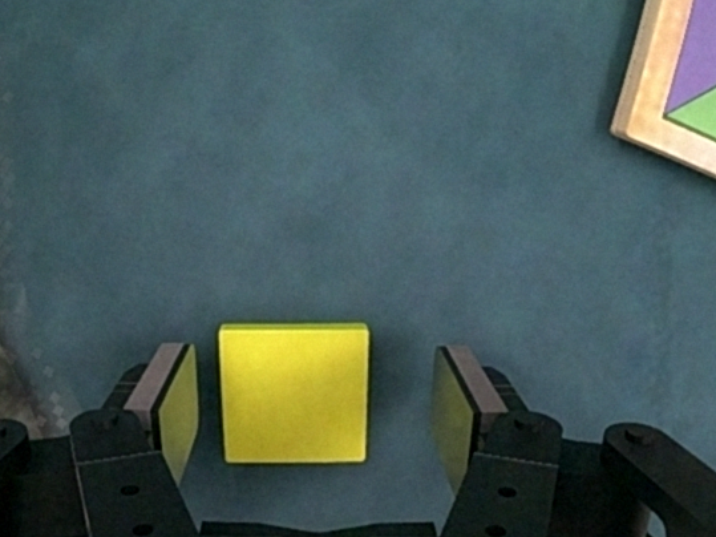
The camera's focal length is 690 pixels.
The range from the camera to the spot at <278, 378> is 16 centimeters.
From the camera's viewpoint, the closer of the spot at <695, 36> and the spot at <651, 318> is the spot at <695, 36>.
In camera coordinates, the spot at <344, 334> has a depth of 16 centimeters.
